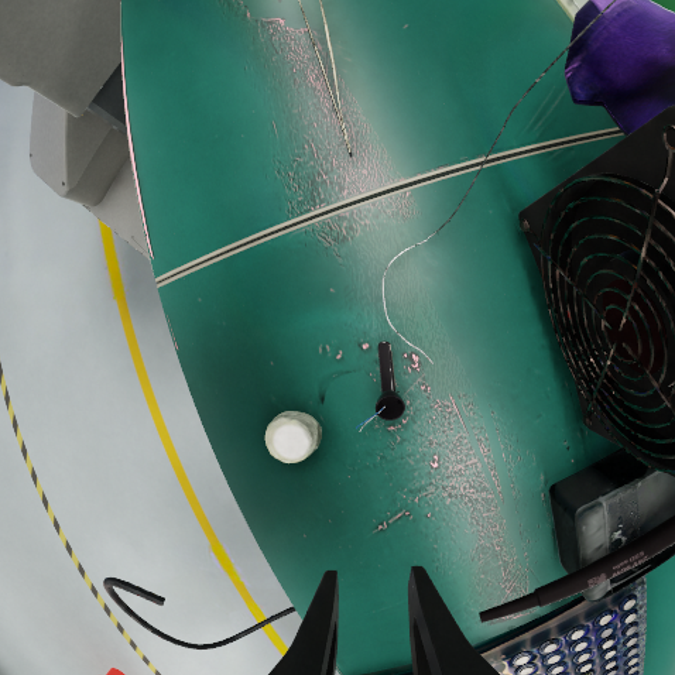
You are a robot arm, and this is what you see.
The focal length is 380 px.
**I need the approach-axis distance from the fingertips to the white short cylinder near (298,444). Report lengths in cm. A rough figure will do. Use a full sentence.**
Measured along the approach axis, the fingertips are short of the white short cylinder near (298,444) by 8 centimetres.

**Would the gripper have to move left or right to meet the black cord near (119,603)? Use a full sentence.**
Relative to the gripper, the black cord near (119,603) is on the left.

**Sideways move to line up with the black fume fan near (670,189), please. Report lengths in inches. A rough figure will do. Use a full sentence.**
The arm's lateral step to align the jaws with the black fume fan near (670,189) is 3 inches to the right.

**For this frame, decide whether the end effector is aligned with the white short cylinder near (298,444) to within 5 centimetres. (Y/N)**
Y

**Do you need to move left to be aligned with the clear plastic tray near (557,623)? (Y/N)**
N

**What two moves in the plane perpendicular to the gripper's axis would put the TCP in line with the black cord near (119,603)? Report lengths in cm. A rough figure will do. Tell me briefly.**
Move 14 centimetres to the left and 10 centimetres down.

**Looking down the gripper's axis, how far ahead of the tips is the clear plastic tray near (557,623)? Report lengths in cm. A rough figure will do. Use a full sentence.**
Along the gripper's pointing direction, the clear plastic tray near (557,623) lies ahead of the fingertips by 3 centimetres.

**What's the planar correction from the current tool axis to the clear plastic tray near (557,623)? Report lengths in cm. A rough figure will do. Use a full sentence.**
Move the gripper 13 centimetres to the right and 15 centimetres down.

